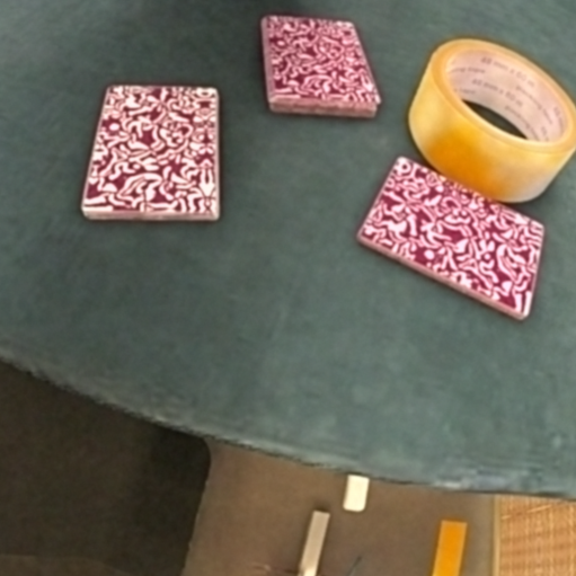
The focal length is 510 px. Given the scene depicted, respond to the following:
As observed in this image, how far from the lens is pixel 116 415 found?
71.8 centimetres

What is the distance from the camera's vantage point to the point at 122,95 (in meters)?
0.26

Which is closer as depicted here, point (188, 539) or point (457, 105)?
point (457, 105)

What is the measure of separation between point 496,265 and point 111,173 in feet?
0.63

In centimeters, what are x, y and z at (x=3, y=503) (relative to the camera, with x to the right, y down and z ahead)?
(-40.6, 32.5, 61.9)

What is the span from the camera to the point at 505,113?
0.30m

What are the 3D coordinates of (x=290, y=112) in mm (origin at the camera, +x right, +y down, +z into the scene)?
(1, -98, 273)

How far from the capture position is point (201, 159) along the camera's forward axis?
24.2 cm

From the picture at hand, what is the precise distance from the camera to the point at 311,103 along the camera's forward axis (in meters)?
0.27

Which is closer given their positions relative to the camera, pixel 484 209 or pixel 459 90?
pixel 484 209

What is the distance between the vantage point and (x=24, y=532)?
0.61 meters

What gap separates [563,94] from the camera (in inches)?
10.32

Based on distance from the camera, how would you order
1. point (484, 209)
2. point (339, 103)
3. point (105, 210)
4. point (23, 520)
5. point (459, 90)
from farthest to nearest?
point (23, 520) → point (459, 90) → point (339, 103) → point (484, 209) → point (105, 210)

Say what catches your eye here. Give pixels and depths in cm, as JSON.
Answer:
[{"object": "pale rail", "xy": [313, 525], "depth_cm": 77.9}, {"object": "pink cards", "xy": [446, 218], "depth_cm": 24.5}, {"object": "pink patterned block", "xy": [126, 171], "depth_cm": 23.1}, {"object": "tape roll", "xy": [469, 162], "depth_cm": 24.8}]

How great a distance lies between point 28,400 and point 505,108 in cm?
73.4

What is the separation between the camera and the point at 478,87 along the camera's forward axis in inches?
11.61

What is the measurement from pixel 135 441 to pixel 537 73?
0.68 meters

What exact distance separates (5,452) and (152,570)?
10.55 inches
